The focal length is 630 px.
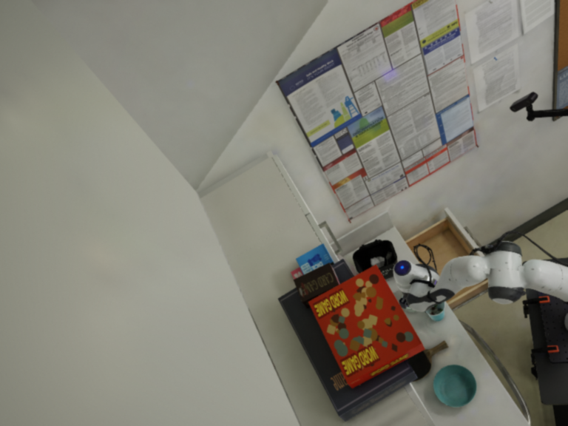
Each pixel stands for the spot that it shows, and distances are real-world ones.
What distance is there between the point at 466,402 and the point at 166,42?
5.904ft

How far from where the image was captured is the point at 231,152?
2242mm

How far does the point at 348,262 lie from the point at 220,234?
3.132 feet

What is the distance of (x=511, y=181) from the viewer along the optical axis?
3.203 m

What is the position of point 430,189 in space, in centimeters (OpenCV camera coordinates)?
(69.0, -11.0, 295.3)

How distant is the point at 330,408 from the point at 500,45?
1515 mm

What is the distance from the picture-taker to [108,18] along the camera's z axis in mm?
1683

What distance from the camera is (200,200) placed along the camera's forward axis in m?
2.310

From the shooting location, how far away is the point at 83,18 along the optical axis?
5.433 ft

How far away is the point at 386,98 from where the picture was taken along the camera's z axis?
2.360m

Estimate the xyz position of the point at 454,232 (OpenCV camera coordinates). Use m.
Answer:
(0.833, 0.096, 3.067)

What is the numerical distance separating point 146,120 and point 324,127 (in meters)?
0.682

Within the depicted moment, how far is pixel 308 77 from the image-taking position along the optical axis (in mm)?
2125

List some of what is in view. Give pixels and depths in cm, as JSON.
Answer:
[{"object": "dark game box", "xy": [315, 279], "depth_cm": 184.9}, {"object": "teal bowl", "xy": [456, 381], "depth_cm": 259.2}, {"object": "red game box", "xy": [366, 311], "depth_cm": 174.3}]

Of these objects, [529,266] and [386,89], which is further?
[386,89]

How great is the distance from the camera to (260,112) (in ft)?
7.076

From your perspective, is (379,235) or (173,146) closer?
(173,146)

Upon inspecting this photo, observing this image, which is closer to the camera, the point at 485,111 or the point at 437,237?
the point at 485,111
